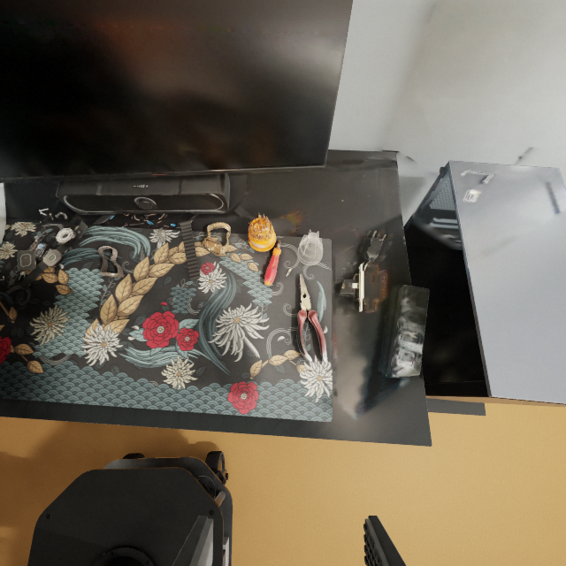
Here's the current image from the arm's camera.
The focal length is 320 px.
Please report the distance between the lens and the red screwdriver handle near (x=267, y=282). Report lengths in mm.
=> Looks like 611 mm.
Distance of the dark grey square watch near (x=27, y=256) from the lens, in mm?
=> 642 mm from the camera.
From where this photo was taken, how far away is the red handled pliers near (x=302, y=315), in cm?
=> Roughly 58.5 cm from the viewpoint.
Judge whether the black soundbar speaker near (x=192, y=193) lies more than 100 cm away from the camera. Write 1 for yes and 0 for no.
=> 0
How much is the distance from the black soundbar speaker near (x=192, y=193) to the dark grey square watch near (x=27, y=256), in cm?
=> Just about 35.7 cm.
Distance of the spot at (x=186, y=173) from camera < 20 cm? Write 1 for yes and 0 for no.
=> 0
